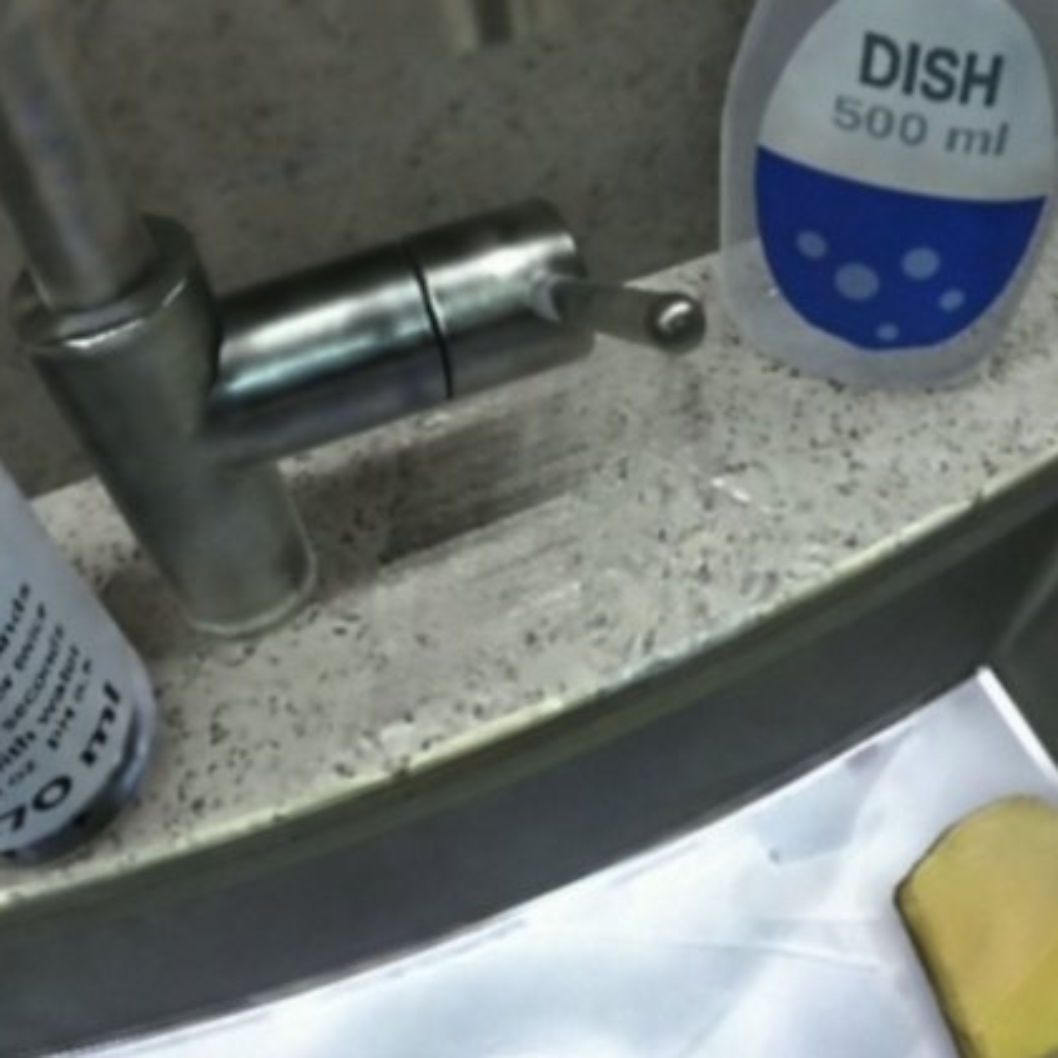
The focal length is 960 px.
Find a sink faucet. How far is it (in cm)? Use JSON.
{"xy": [214, 403], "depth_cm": 18.2}
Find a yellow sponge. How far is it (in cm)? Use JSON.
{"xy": [1031, 958], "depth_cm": 25.1}
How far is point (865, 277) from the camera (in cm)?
23.2
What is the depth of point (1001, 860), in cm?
27.7
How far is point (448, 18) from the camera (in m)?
0.22
